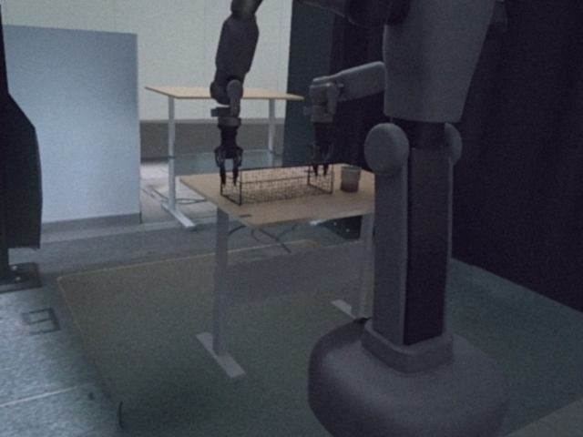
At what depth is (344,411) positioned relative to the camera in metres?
1.492

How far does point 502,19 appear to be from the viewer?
1495 millimetres

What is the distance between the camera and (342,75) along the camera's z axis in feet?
5.971

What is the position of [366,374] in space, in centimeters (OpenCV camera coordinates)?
(21.7, 45.1, 153.4)

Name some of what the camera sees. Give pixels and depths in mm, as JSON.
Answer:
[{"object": "silver metal cup", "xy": [352, 173], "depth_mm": 1907}]

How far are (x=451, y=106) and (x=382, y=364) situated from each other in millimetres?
765

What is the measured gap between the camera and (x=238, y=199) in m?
1.751

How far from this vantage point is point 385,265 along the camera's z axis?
1546mm

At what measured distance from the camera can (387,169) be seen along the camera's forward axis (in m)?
1.453

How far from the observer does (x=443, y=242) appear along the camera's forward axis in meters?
1.554

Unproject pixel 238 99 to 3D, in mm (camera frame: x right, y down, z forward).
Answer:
(-163, -363, 1622)

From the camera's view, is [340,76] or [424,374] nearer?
[424,374]

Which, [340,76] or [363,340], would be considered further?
[340,76]

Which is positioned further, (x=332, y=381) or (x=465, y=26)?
(x=332, y=381)

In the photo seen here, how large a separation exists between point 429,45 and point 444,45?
0.037 meters

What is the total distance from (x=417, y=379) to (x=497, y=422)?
0.828 ft

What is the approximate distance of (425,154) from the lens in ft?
4.835

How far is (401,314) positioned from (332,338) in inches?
11.32
